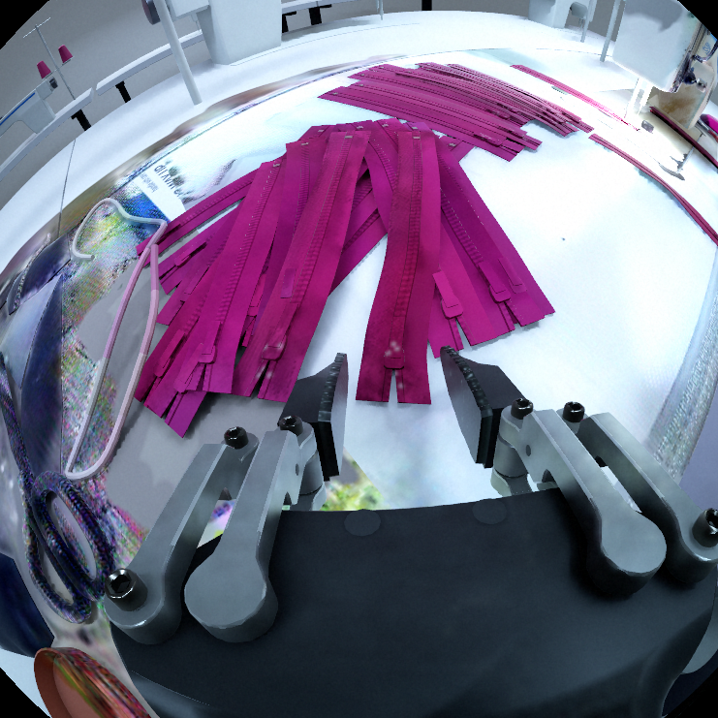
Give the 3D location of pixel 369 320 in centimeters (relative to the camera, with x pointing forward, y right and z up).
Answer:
(16.0, 0.5, 1.9)

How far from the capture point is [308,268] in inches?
6.38

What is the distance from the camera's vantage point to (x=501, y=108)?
250mm

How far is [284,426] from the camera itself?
0.234ft

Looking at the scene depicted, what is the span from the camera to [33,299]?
0.206 metres

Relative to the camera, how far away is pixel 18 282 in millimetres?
215

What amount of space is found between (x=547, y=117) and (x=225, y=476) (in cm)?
40.4

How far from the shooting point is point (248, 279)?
0.544 feet

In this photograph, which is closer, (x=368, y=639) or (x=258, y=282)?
(x=368, y=639)

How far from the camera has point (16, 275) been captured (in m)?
0.238

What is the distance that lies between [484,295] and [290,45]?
0.700m

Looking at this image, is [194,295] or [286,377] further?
[194,295]

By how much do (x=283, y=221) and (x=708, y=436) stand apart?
2.564 ft

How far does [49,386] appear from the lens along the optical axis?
0.164 metres

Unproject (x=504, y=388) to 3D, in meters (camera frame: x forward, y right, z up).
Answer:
(0.087, 0.041, -0.008)

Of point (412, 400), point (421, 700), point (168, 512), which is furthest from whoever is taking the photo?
point (412, 400)

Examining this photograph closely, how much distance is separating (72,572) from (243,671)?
0.629 feet
